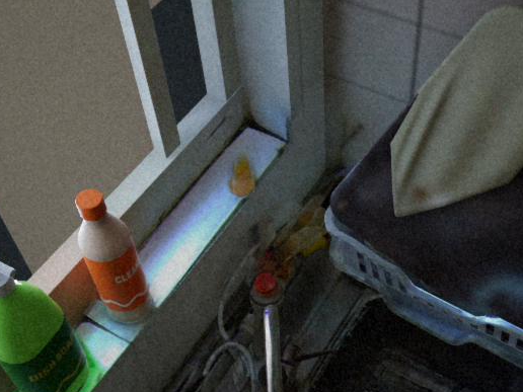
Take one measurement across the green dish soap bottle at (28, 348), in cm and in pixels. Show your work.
True size ≈ 8.6 cm
Opposite edges: (0, 364), (70, 326)
Apparent size = √((70 − 0)² + (364 − 326)²) = 80 px
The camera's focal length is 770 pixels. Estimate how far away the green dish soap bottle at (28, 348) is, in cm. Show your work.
Distance = focal length × true size ÷ apparent size = 770 × 8.6 ÷ 80 = 82.8 cm
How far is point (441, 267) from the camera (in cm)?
115.9
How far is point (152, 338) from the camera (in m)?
1.049
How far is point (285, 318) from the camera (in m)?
1.301
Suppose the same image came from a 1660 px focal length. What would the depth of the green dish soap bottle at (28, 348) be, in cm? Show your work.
Distance = focal length × true size ÷ apparent size = 1660 × 8.6 ÷ 80 = 178.4 cm
